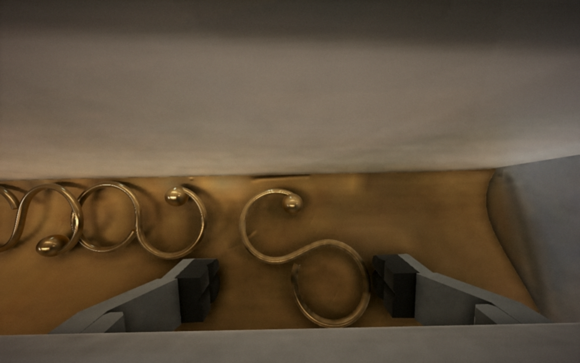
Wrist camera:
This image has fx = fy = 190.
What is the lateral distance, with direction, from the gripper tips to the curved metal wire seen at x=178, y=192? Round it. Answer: Estimate: 6 centimeters left.
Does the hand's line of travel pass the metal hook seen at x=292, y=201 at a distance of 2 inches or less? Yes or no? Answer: yes
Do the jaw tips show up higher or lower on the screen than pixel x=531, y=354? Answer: The jaw tips are higher in the 2D image.
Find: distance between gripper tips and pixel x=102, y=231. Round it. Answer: It's 11 centimeters.
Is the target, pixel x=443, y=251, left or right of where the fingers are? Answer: Right.
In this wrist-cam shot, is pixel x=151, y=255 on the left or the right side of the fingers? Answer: It's left for pixel x=151, y=255.
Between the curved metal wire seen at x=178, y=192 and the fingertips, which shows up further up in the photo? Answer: The curved metal wire seen at x=178, y=192 is further up in the photo.
